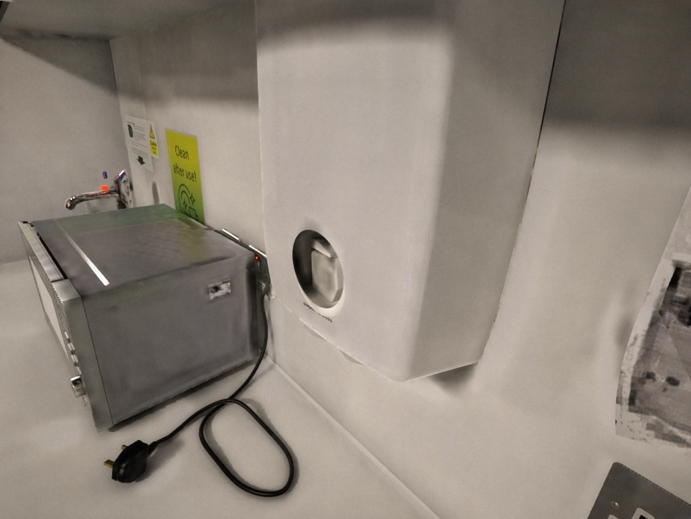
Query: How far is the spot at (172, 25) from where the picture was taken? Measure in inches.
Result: 31.6
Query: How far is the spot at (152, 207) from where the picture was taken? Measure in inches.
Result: 36.9
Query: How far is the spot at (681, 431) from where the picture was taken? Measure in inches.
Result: 11.0
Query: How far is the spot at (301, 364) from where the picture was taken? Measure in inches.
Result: 27.9
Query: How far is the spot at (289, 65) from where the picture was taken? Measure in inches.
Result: 12.8
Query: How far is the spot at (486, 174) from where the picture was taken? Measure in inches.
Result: 11.4
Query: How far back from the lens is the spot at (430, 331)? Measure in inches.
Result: 12.8
